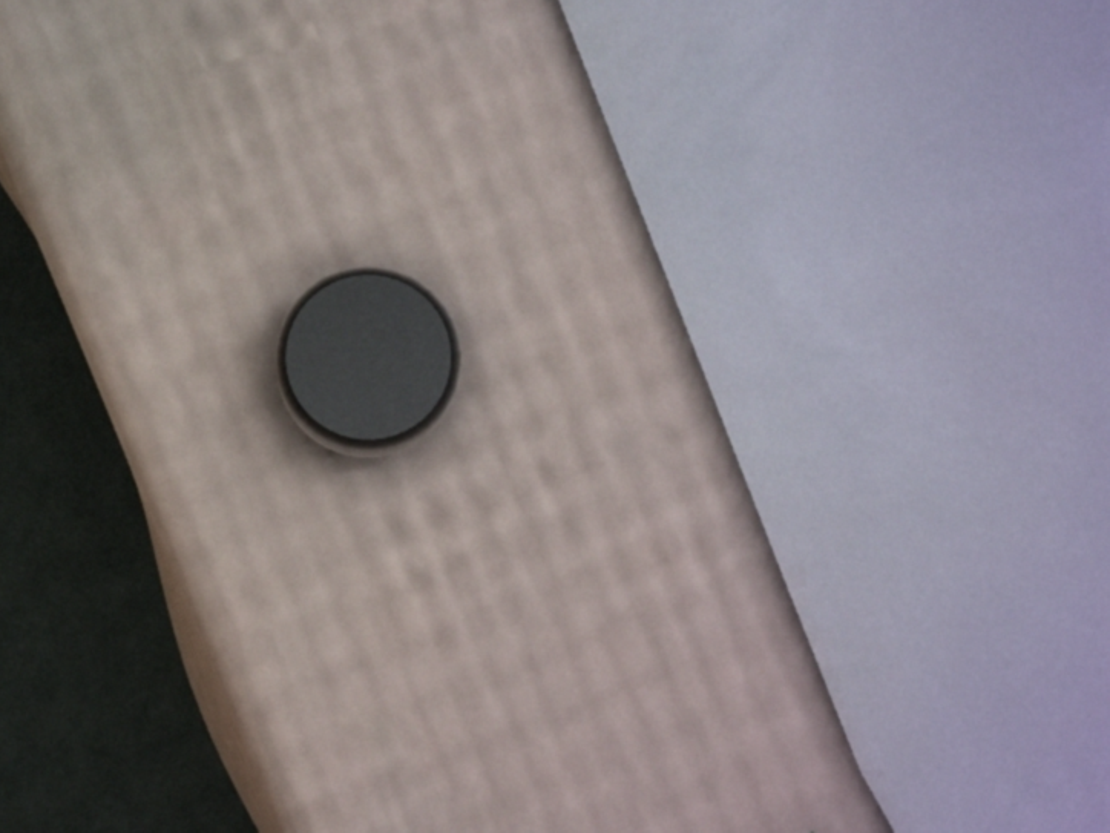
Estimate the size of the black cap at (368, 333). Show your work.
True size ≈ 3.7 cm
Opposite edges: (368, 265), (368, 457)
Size in pixels = 457 − 265 = 192 px
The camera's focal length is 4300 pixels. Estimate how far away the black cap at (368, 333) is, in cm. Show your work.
Distance = focal length × true size ÷ size in pixels = 4300 × 3.7 ÷ 192 = 82.9 cm
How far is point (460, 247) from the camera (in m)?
0.858
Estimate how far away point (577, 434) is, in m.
0.854
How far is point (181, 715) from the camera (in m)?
1.568
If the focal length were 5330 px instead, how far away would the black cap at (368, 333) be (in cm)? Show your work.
Distance = focal length × true size ÷ size in pixels = 5330 × 3.7 ÷ 192 = 102.7 cm
